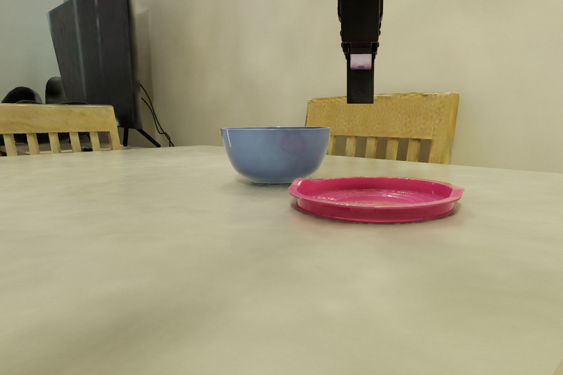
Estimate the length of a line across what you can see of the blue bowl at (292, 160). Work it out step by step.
True size ≈ 12.7 cm
Opposite edges: (227, 155), (325, 155)
Size in the image = 325 − 227 = 98 px
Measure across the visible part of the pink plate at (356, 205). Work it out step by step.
True size ≈ 14.2 cm
Opposite edges: (297, 199), (459, 199)
Size in the image = 459 − 297 = 162 px
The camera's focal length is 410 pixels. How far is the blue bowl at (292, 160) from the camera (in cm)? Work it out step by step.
Depth = focal length × true size ÷ size in the image = 410 × 12.7 ÷ 98 = 53.1 cm
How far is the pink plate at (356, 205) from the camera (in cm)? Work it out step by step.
Depth = focal length × true size ÷ size in the image = 410 × 14.2 ÷ 162 = 35.9 cm
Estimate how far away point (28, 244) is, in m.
0.294
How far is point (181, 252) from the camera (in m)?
0.275
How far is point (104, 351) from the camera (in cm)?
15.9
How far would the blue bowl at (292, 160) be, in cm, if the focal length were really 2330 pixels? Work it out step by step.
Depth = focal length × true size ÷ size in the image = 2330 × 12.7 ÷ 98 = 301.9 cm
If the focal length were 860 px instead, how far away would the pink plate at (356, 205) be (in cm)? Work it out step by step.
Depth = focal length × true size ÷ size in the image = 860 × 14.2 ÷ 162 = 75.4 cm
